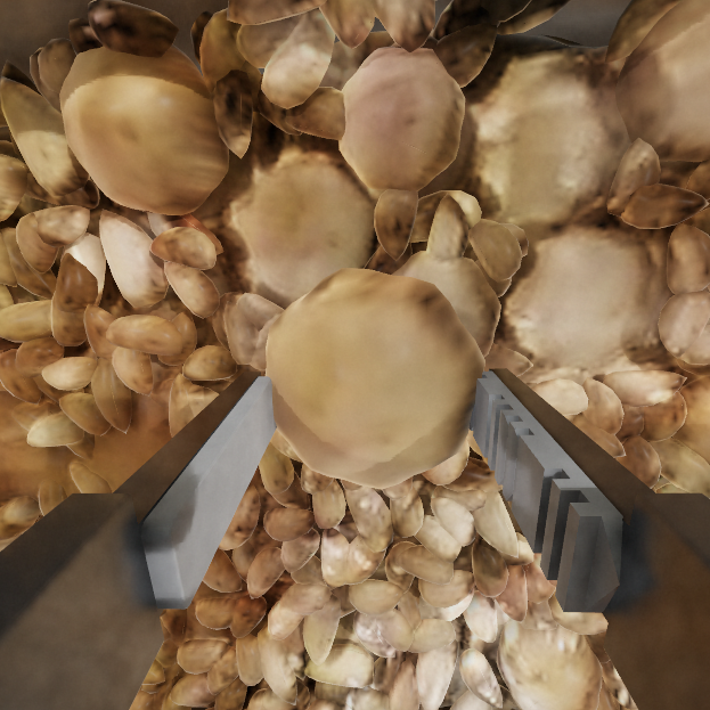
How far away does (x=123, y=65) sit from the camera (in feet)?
0.322

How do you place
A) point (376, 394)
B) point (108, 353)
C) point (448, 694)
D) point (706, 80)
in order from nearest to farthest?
point (376, 394)
point (706, 80)
point (108, 353)
point (448, 694)

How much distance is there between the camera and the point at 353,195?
5.11 inches

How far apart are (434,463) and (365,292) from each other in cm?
3.5

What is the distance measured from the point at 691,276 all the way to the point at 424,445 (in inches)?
4.49

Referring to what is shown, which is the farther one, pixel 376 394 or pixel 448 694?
pixel 448 694

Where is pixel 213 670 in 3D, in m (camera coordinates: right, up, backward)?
(-0.060, -0.134, -0.166)

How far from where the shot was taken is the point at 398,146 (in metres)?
0.103

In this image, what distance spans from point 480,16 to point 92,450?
192mm

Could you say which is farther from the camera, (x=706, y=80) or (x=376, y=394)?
(x=706, y=80)

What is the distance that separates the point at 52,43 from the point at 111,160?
0.032 metres

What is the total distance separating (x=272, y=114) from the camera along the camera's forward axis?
112 millimetres

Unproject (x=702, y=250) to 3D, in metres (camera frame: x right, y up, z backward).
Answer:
(0.106, 0.032, -0.120)

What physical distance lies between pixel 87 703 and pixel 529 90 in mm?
158

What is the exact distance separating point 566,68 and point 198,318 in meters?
0.145

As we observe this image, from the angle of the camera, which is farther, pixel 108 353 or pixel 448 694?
pixel 448 694

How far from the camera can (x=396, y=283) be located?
7.5cm

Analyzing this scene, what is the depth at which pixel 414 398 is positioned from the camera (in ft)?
0.221

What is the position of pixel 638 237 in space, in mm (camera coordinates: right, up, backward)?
(97, 40, -134)

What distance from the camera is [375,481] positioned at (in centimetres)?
7.6

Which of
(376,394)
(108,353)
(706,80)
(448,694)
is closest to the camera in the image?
(376,394)

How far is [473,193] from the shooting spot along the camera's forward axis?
129 mm

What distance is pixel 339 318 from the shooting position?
2.72 inches
